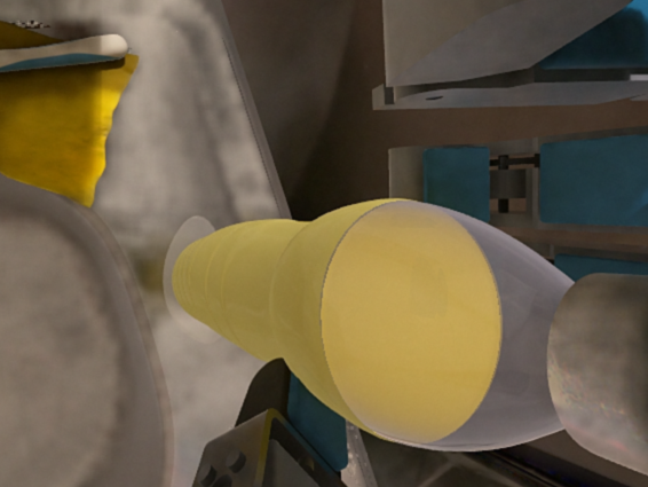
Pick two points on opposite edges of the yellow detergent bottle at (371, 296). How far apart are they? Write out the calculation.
Actual size ≈ 5.1 cm
Edges: (362, 429), (378, 199)
Apparent size = √((378 − 362)² + (429 − 199)²) = 231 px
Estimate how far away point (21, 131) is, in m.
0.247
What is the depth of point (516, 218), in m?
0.116
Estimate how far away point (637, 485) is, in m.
0.229
